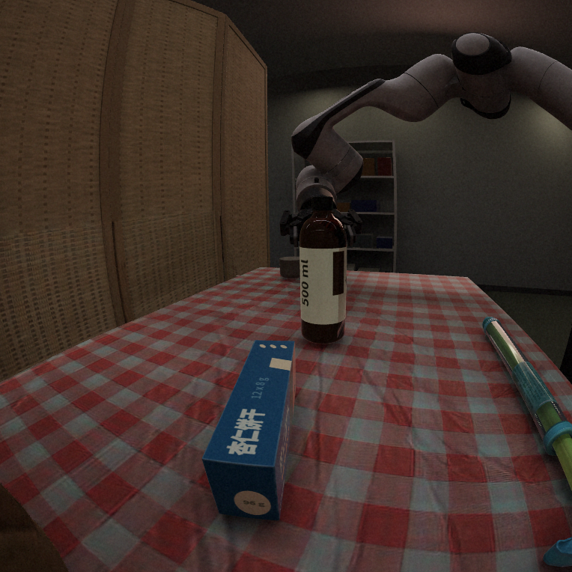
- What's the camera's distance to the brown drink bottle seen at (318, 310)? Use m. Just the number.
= 0.388
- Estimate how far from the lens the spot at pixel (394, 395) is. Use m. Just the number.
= 0.277
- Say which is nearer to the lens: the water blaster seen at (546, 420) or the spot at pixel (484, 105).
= water blaster seen at (546, 420)
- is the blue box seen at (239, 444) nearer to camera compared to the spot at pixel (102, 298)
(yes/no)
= yes
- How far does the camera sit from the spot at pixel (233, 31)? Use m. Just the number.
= 0.820
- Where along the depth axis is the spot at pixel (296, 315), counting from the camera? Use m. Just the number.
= 0.534
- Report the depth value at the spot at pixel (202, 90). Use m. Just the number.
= 0.763
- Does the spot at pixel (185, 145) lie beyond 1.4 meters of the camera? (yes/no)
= no
